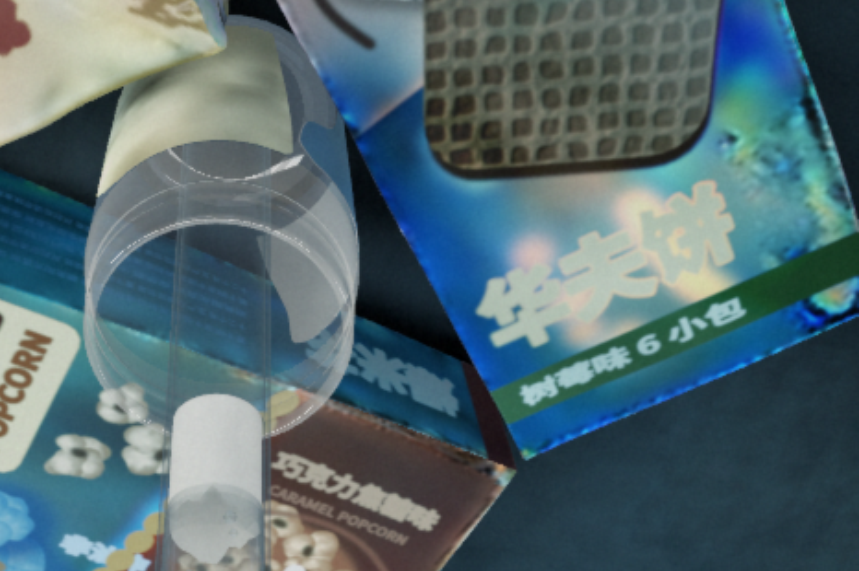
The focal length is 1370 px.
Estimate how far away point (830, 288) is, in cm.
33.0
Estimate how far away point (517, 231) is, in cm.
32.0
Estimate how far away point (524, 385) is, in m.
0.34
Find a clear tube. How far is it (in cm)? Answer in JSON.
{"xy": [220, 535], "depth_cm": 23.5}
